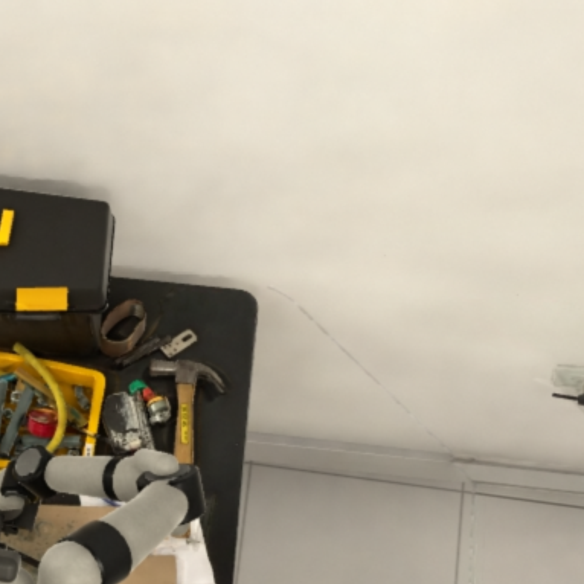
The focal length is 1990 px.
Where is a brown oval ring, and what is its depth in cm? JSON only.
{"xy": [119, 313], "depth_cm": 332.6}
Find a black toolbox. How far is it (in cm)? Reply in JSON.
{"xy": [17, 244], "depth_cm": 312.3}
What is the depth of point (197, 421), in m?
3.275
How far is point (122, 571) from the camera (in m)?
2.537
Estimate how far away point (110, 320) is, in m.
3.316
